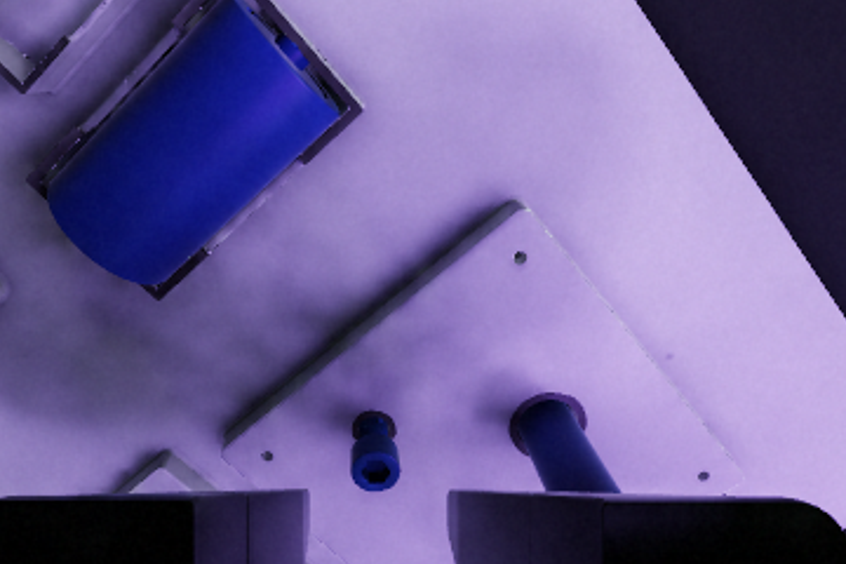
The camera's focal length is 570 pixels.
<question>What's the straight-line gap from fingertip to the small blue fastener? Roughly is fine.</question>
<answer>approximately 1 cm</answer>
<question>The point at <99, 325> sideways from the fingers: how far? Roughly is fine.</question>
<answer>left by 8 cm</answer>
<question>what correction lines the end effector up with the point at <247, 417>? horizontal and vertical
Roughly is fine.</question>
<answer>left by 4 cm; up by 1 cm</answer>
<question>Robot, how far forward along the tool axis is the point at <247, 417> from your fingertips? Roughly is fine.</question>
<answer>approximately 3 cm</answer>
<question>Report the depth value at the point at <99, 325>. Roughly is fine.</question>
<answer>approximately 16 cm</answer>
<question>Does the robot need to move its hand up or down, as its camera sees things, to point at the point at <99, 325>?</question>
<answer>up</answer>
